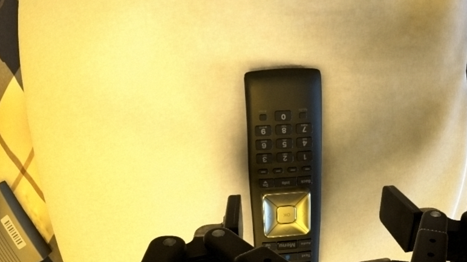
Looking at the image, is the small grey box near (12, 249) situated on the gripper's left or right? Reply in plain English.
The lateral correction needed for the small grey box near (12, 249) is to the left.
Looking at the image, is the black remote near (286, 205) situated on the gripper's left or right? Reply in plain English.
The lateral correction needed for the black remote is to the left.
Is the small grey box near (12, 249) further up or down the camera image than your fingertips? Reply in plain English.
The small grey box near (12, 249) is further down in the camera image.
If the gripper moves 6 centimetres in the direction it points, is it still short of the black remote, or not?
no
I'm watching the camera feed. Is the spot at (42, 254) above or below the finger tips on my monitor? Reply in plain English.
In the image, the spot at (42, 254) is below the finger tips.
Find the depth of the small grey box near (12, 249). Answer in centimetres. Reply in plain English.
The small grey box near (12, 249) has a depth from the camera of 27.5 centimetres.
